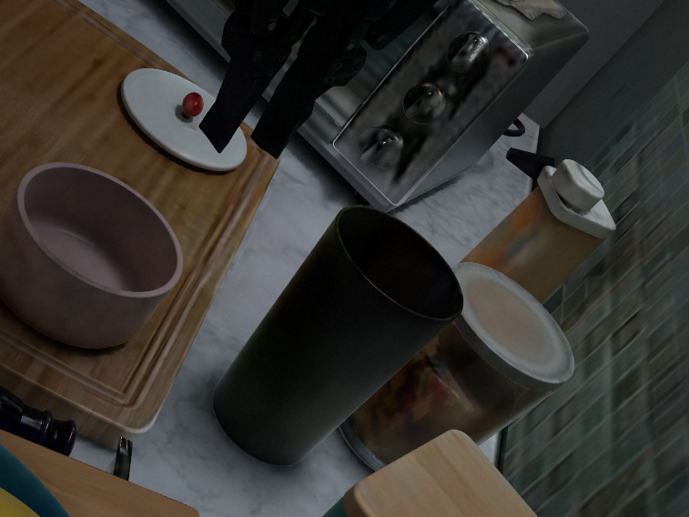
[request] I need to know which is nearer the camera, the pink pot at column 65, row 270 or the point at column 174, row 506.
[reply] point at column 174, row 506
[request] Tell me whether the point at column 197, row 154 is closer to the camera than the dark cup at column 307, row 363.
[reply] no
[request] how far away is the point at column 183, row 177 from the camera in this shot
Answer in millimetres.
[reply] 908
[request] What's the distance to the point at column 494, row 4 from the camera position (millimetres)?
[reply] 1040
